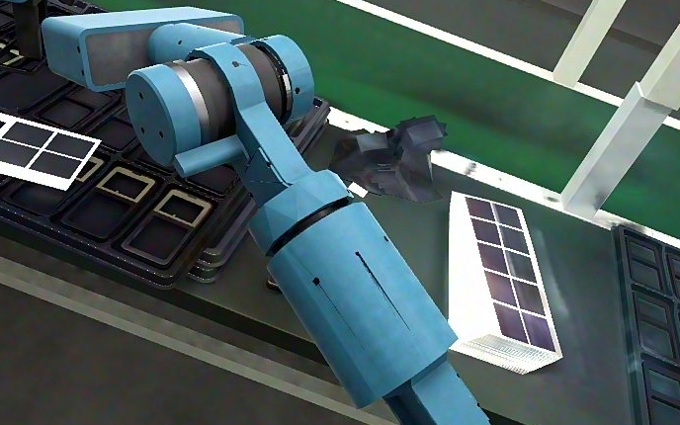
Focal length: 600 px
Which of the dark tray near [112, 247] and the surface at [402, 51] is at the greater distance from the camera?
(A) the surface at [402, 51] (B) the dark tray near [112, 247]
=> A
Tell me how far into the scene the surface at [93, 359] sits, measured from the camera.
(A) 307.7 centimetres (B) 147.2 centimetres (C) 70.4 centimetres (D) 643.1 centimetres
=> B
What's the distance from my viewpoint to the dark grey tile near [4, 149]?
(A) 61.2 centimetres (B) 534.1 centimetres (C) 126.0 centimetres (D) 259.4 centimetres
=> A
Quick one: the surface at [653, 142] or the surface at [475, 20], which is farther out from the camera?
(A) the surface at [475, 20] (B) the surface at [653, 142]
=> A
